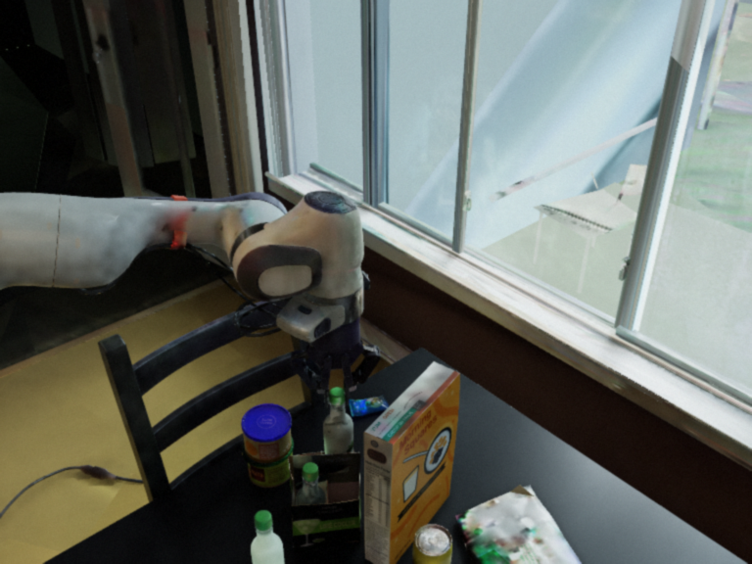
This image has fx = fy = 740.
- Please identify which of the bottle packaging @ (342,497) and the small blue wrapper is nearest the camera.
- Of the bottle packaging @ (342,497) and the small blue wrapper, the camera is closer to the bottle packaging.
